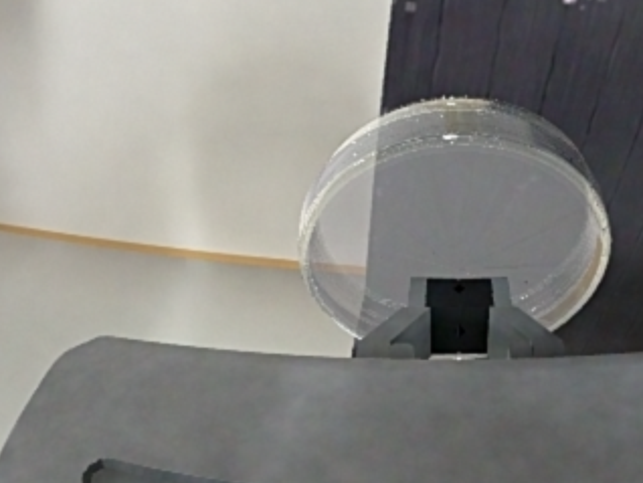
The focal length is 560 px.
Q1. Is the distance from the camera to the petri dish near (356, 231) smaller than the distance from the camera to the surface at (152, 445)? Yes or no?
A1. No.

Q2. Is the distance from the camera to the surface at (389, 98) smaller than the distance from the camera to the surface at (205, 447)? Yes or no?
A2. No.

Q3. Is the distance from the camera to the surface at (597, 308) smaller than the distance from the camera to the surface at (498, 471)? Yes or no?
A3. No.

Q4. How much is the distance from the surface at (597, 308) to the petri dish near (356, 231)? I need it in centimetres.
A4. 10.7

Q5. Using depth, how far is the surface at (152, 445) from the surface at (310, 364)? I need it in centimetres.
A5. 3.9

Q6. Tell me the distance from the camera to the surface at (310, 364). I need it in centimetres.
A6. 12.2

